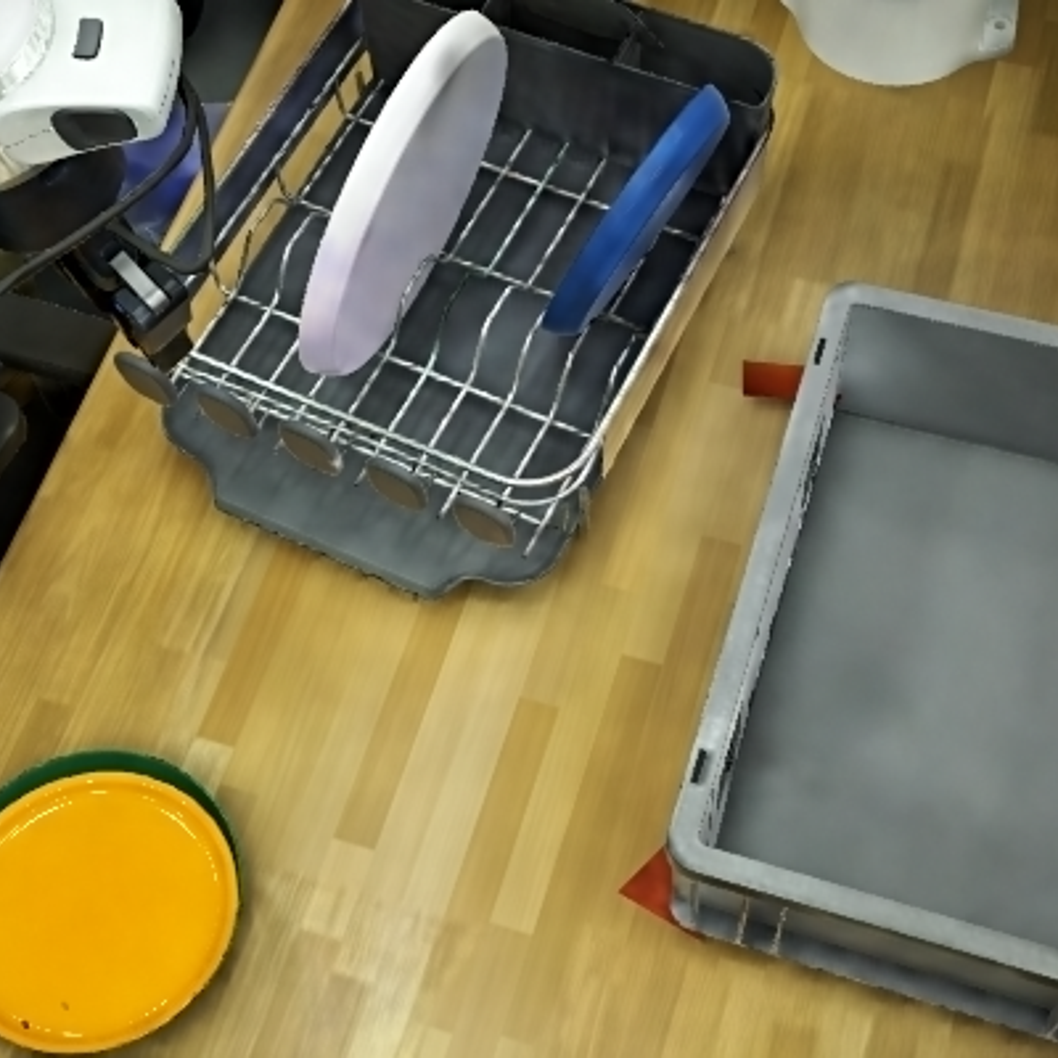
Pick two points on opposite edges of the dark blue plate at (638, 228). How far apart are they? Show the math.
True size ≈ 17.5 cm
Edges: (555, 333), (721, 95)
Apparent size = sqrt((721 - 555)^2 + (333 - 95)^2) = 290 px
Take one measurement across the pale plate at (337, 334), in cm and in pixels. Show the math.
True size ≈ 23.4 cm
Edges: (315, 372), (491, 21)
Apparent size = sqrt((491 - 315)^2 + (372 - 21)^2) = 393 px
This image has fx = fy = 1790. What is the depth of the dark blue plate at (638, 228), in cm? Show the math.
Depth = focal length * true size / apparent size = 1790 * 17.5 / 290 = 108.0 cm
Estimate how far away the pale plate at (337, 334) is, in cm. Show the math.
Depth = focal length * true size / apparent size = 1790 * 23.4 / 393 = 106.6 cm
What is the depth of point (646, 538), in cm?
117.5
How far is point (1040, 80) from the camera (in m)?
1.335
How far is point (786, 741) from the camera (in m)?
1.096
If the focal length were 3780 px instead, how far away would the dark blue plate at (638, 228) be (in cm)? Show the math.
Depth = focal length * true size / apparent size = 3780 * 17.5 / 290 = 228.1 cm
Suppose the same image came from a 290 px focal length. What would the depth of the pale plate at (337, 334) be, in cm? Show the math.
Depth = focal length * true size / apparent size = 290 * 23.4 / 393 = 17.3 cm
